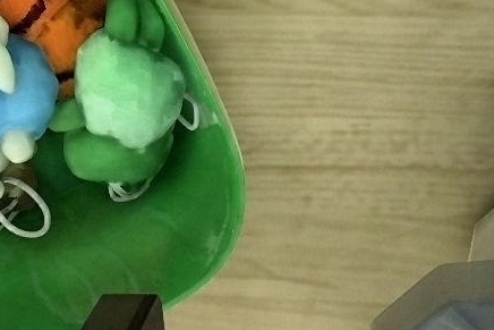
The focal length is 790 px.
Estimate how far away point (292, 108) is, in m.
0.332
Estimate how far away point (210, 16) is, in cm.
32.5
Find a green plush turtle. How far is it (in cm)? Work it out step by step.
Position in the image: (112, 73)
Endpoints: (89, 181), (159, 16)
Size in the image = √((159 - 89)² + (181 - 16)²) = 179 px
Physical size ≈ 7.1 cm
Depth = focal length · physical size / size in the image = 790 · 7.1 / 179 = 31.3 cm
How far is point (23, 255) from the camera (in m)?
0.341
